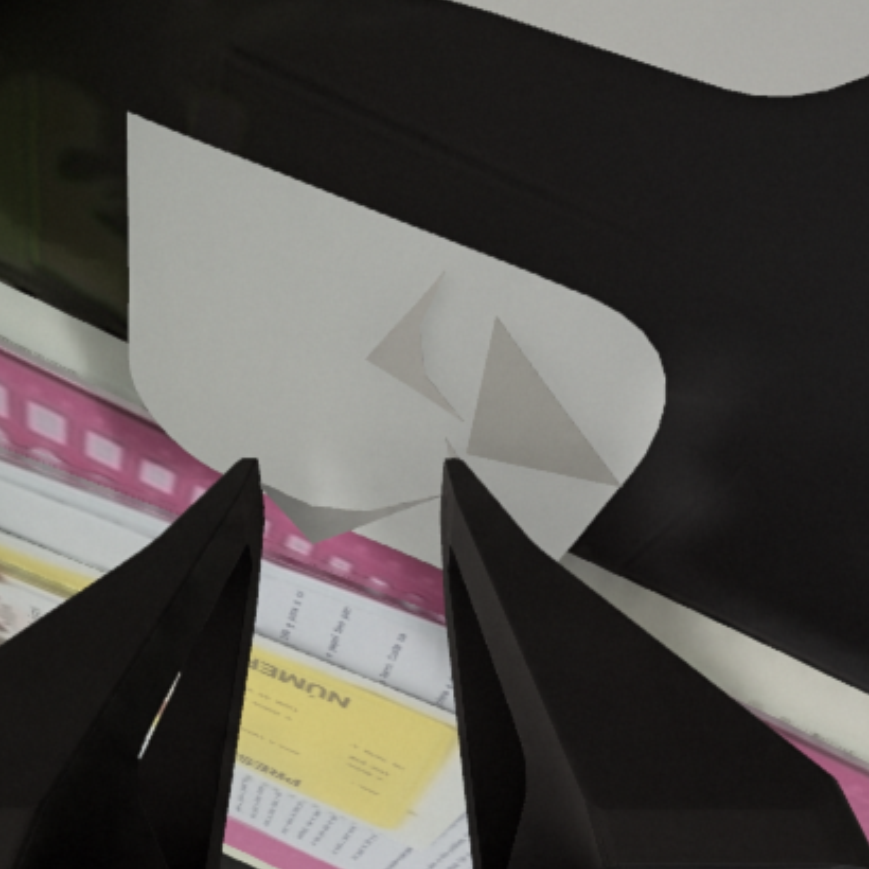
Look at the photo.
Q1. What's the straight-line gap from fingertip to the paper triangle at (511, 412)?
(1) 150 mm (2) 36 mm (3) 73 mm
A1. (2) 36 mm

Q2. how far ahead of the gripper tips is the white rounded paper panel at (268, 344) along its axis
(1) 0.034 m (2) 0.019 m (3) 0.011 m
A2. (1) 0.034 m

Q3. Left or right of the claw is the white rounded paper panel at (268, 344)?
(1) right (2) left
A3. (2) left

